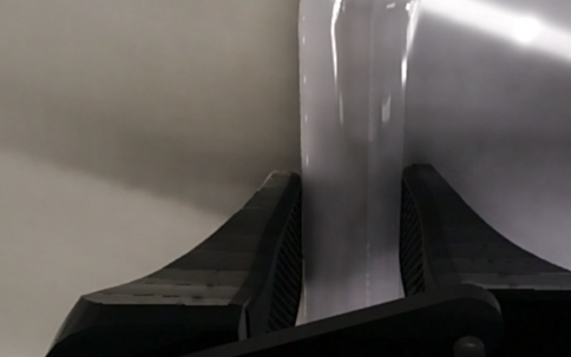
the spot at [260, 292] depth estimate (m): 0.102
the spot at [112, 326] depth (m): 0.086
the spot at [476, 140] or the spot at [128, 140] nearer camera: spot at [476, 140]
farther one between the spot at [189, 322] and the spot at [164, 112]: spot at [164, 112]
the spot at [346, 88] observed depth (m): 0.138
